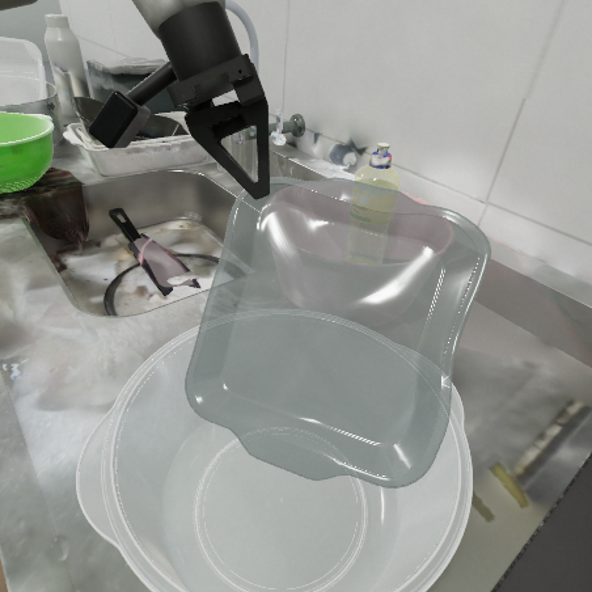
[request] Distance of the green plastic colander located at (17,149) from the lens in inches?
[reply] 31.7 inches
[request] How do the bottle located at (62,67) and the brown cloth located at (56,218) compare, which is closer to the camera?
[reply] the brown cloth
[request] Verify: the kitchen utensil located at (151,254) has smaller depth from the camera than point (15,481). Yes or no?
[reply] no
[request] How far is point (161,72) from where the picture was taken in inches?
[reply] 13.0 inches
